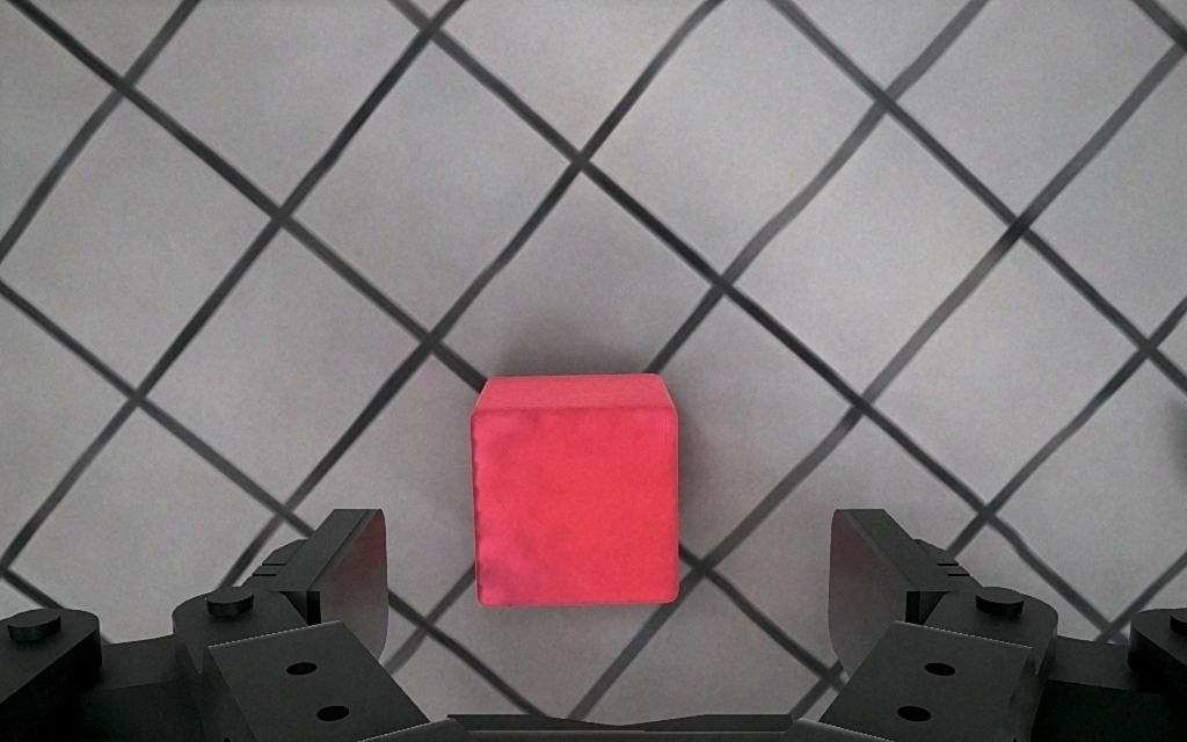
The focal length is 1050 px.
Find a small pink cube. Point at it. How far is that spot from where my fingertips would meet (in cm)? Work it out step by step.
Where the fingertips would meet: pixel (608, 570), depth ≈ 16.1 cm
Small pink cube: pixel (565, 439), depth ≈ 17.9 cm
Forward = object depth − fingertip depth = 17.9 − 16.1 = 1.8 cm
Right of the fingertips ≈ -0.7 cm
Down from the fingertips ≈ -1.9 cm
Straight-line distance = √(forward² + right² + down²) = √(1.8² + (-0.7)² + (-1.9)²) = 2.7 cm
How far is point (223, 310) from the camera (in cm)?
21.2
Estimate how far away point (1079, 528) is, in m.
0.222
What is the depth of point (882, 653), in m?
0.091
